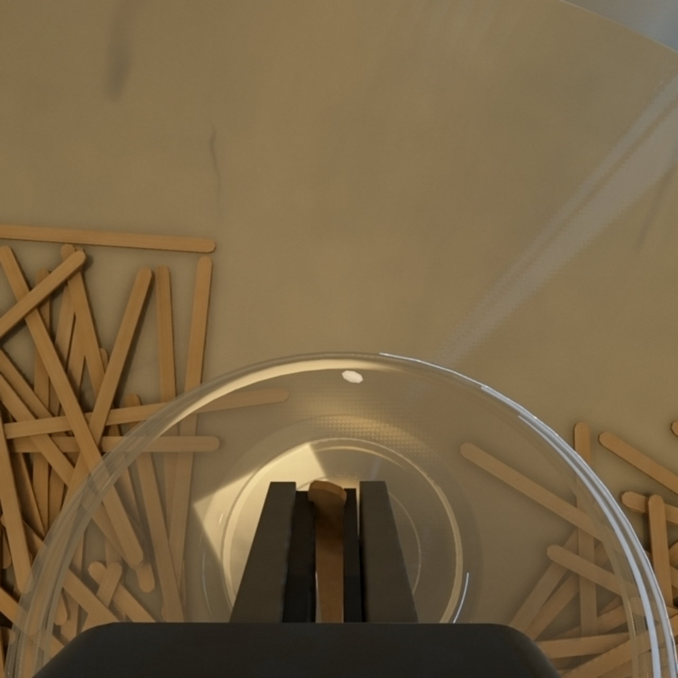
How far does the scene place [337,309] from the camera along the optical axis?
0.275 meters

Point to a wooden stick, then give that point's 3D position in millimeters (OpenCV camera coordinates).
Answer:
[15, 428], at (-119, 33, 257)

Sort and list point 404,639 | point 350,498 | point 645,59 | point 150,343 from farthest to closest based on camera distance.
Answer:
1. point 645,59
2. point 150,343
3. point 350,498
4. point 404,639

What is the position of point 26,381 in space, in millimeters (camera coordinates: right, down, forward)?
(-120, 16, 267)

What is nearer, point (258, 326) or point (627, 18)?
point (258, 326)

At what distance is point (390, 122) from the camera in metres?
0.290

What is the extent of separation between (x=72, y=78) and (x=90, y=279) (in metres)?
0.089

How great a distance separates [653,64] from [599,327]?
0.118m

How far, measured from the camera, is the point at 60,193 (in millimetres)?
285

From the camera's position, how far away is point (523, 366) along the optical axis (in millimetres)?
271

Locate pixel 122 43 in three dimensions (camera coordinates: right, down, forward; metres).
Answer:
(-0.093, -0.127, 0.298)

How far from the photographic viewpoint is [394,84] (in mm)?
294

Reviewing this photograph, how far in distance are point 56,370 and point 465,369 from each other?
0.513ft

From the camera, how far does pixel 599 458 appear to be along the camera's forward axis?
0.867 feet

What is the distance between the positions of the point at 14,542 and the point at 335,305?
144 mm

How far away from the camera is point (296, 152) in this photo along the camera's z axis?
0.288 meters

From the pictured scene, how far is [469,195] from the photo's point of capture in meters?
0.284

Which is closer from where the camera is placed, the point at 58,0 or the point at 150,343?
the point at 150,343
